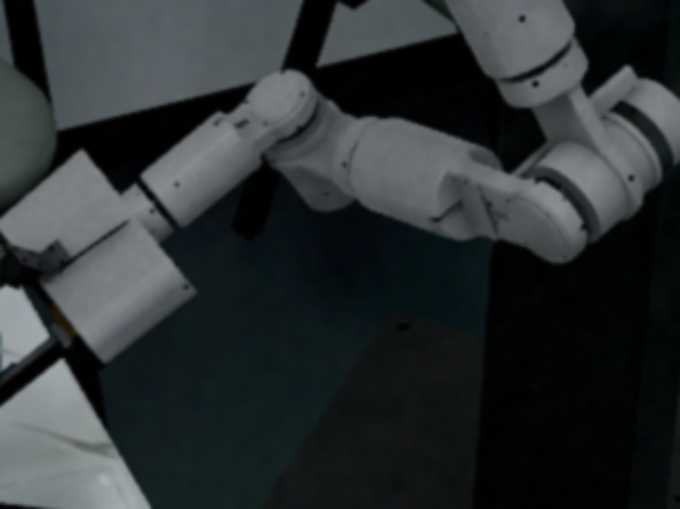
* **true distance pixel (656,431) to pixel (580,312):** 0.19 m
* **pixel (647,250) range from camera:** 4.21 m
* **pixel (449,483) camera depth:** 4.68 m
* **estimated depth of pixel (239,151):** 3.85 m
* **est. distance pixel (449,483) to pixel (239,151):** 0.89 m
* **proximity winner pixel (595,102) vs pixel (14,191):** pixel (595,102)
